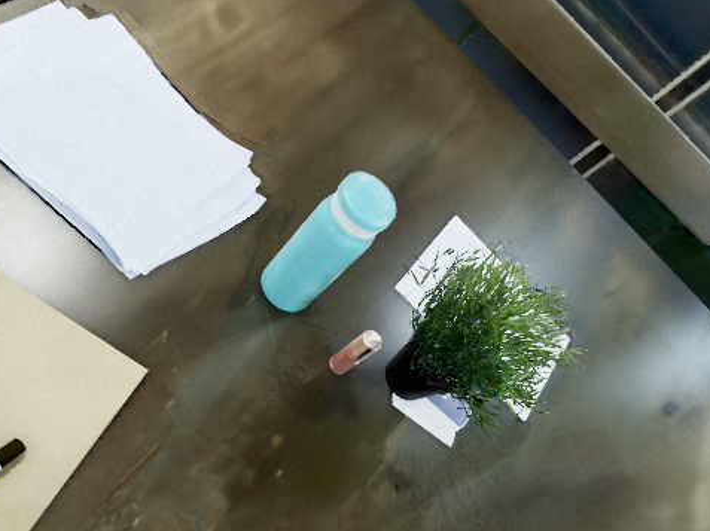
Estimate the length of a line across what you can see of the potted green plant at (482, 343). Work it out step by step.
True size ≈ 17.0 cm
Edge pixels: (421, 297), (537, 384)
Size in pixels = √((537 - 421)² + (384 - 297)²) = 145 px
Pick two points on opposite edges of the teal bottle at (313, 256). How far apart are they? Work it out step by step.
True size ≈ 6.5 cm
Edge pixels: (293, 236), (334, 277)
Size in pixels = √((334 - 293)² + (277 - 236)²) = 58 px
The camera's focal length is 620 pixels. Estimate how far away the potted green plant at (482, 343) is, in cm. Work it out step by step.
Depth = focal length × true size / size in pixels = 620 × 17.0 / 145 = 72.7 cm
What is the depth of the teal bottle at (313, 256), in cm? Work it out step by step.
Depth = focal length × true size / size in pixels = 620 × 6.5 / 58 = 69.5 cm
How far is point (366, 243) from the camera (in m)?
0.65
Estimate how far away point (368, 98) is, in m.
1.01
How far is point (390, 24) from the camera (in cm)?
113.0
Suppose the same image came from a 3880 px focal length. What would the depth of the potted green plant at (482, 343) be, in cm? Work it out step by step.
Depth = focal length × true size / size in pixels = 3880 × 17.0 / 145 = 454.9 cm
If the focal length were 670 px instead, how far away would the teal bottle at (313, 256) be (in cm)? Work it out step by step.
Depth = focal length × true size / size in pixels = 670 × 6.5 / 58 = 75.1 cm
